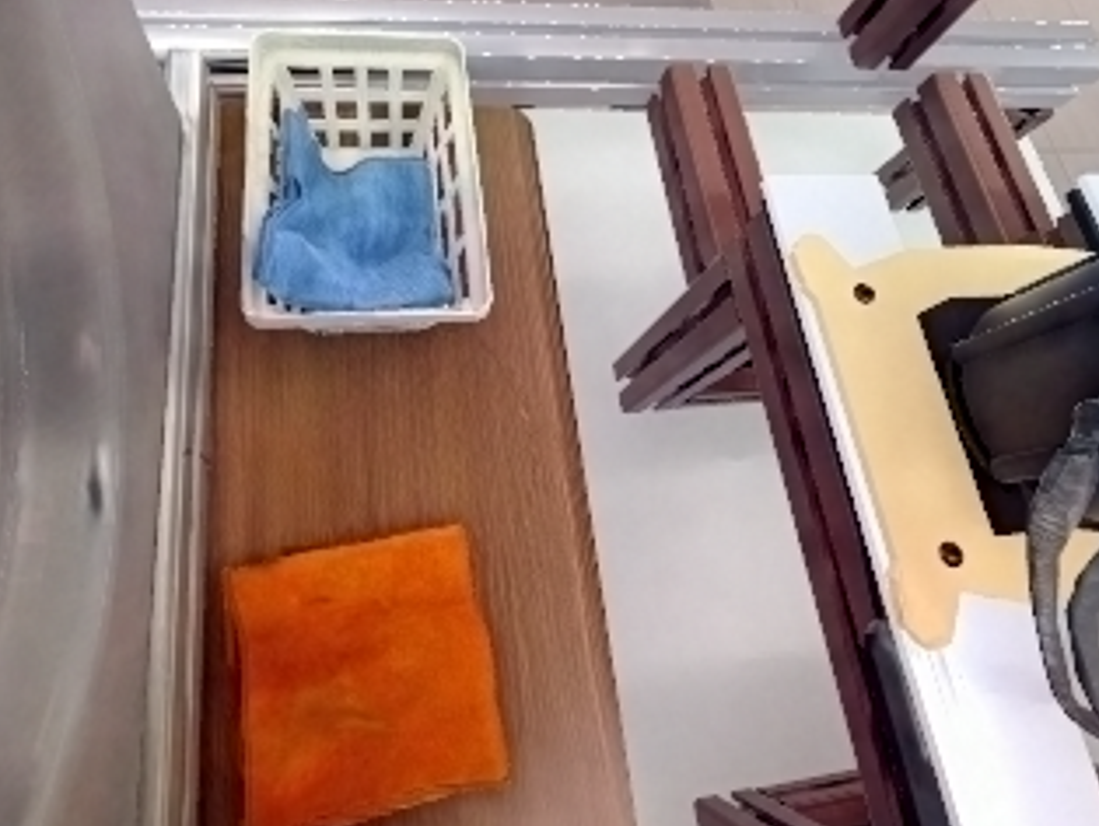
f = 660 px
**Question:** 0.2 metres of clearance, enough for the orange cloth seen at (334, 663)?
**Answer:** yes

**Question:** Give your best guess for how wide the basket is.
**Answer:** 0.102 metres

